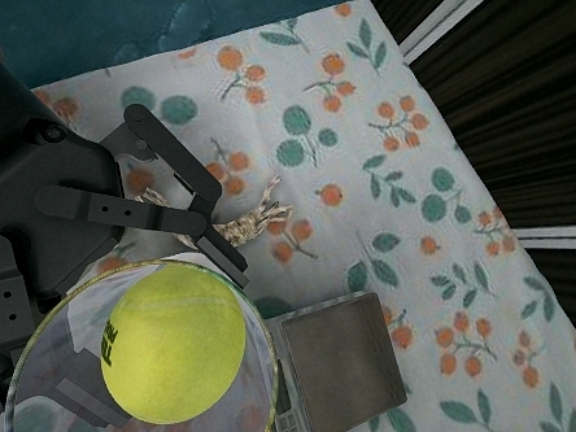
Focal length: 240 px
**For this image, determine the depth of the beige knotted rope @ (227, 230).**
About 21.6 cm

**Between the point at (526, 61) and the beige knotted rope @ (227, 230), how far is it?**
About 65.2 cm

**Please verify whether the lens is less than 6 cm from the point at (228, 344).**
No

**Please tell me the depth of the yellow tennis ball @ (174, 324) as seen from the camera.**
About 8.7 cm

**Quick one: depth of the point at (526, 61)?**
About 54.2 cm

